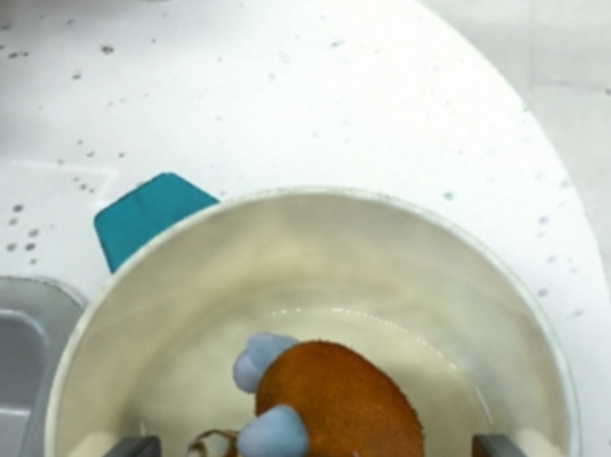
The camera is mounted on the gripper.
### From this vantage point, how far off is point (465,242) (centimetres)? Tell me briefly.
21.8cm or so.

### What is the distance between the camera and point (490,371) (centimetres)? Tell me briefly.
Its depth is about 24.6cm.

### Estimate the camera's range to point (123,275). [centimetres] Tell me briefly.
Around 21.4cm.

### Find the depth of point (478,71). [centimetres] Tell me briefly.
32.7cm.

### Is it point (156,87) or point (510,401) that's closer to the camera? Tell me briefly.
Point (510,401) is closest.

